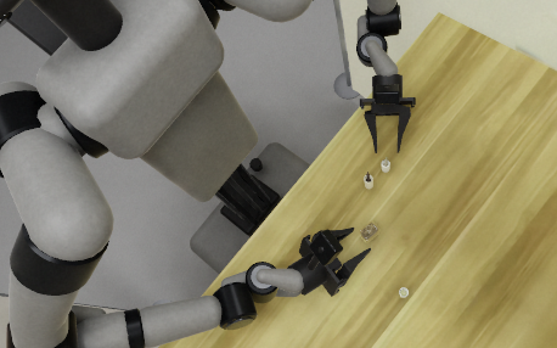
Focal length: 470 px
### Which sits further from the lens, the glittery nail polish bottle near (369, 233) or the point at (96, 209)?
the glittery nail polish bottle near (369, 233)

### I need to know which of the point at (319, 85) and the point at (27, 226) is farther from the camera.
the point at (319, 85)

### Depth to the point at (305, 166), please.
157.3 centimetres

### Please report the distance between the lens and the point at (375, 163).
94.5 centimetres

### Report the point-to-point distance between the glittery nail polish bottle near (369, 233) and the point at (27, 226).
57.7 centimetres

